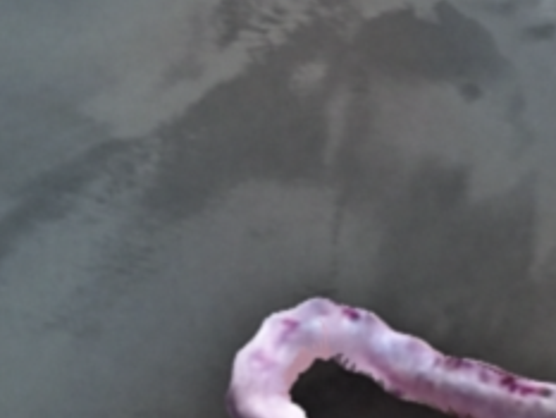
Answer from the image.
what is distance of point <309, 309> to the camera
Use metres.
0.175
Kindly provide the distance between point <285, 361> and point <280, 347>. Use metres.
0.002
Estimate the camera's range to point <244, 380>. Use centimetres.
16.5
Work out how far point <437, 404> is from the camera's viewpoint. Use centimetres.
17.8
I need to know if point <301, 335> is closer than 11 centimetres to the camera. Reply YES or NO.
NO.
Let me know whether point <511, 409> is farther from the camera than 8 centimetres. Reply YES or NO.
YES.
